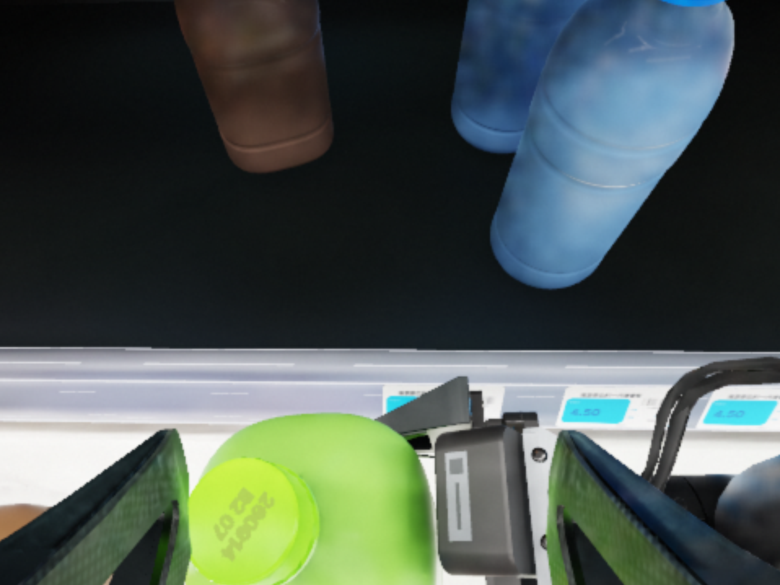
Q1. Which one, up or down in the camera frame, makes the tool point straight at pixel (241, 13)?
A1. up

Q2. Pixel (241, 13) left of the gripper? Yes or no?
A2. yes

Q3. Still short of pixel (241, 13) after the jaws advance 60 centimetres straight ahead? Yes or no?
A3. no

